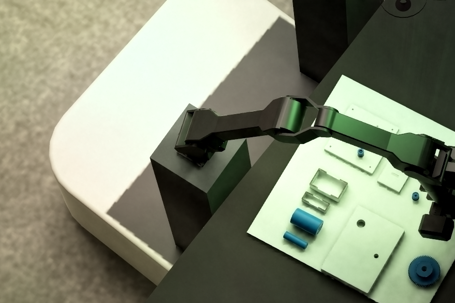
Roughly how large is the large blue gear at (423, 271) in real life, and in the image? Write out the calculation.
True size ≈ 6.2 cm
Endpoints: (408, 271), (440, 271)
Apparent size = 440 - 408 = 32 px
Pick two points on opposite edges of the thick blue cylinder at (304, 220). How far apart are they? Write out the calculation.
True size ≈ 6.5 cm
Endpoints: (292, 214), (321, 229)
Apparent size = sqrt((321 - 292)^2 + (229 - 214)^2) = 33 px
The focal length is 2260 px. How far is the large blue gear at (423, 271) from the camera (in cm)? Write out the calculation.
Distance from the camera = focal length * true size / apparent size = 2260 * 6.2 / 32 = 437.9 cm
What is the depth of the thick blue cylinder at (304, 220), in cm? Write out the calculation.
Distance from the camera = focal length * true size / apparent size = 2260 * 6.5 / 33 = 445.2 cm
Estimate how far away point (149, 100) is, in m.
5.198
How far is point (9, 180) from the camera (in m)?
5.482
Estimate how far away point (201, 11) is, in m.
5.261
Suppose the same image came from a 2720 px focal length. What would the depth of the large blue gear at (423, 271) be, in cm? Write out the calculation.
Distance from the camera = focal length * true size / apparent size = 2720 * 6.2 / 32 = 527.0 cm
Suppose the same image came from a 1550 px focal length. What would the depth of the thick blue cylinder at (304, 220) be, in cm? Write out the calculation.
Distance from the camera = focal length * true size / apparent size = 1550 * 6.5 / 33 = 305.3 cm
